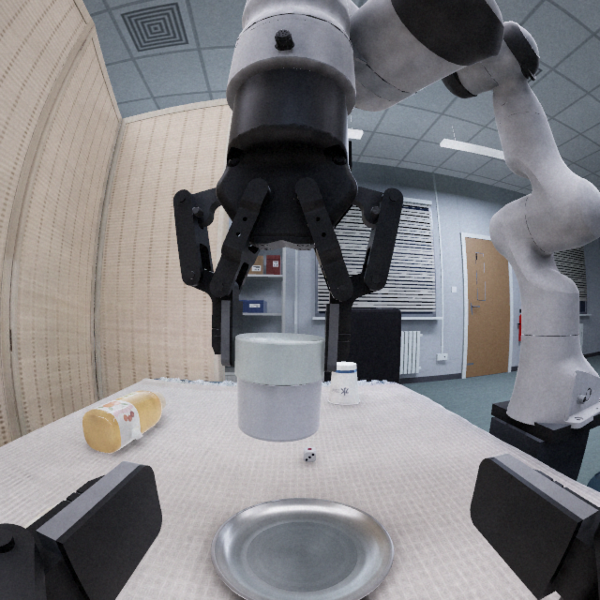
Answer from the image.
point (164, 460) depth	0.33m
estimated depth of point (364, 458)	0.36m
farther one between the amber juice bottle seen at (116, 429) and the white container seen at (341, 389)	The white container
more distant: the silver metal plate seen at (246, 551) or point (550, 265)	Point (550, 265)
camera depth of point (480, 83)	0.40m
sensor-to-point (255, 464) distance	0.34m
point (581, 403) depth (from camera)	0.32m
